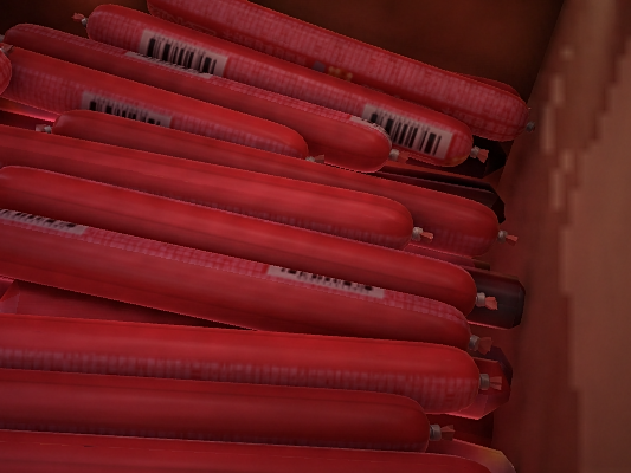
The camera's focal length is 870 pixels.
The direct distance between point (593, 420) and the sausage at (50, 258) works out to 6 inches.
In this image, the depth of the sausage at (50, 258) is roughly 9 inches.
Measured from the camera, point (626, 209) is 6 inches away.
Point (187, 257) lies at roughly 9 inches from the camera.
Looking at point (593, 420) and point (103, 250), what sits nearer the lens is point (593, 420).
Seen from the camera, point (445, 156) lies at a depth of 11 inches.
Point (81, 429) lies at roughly 7 inches from the camera.
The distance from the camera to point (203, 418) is 8 inches.
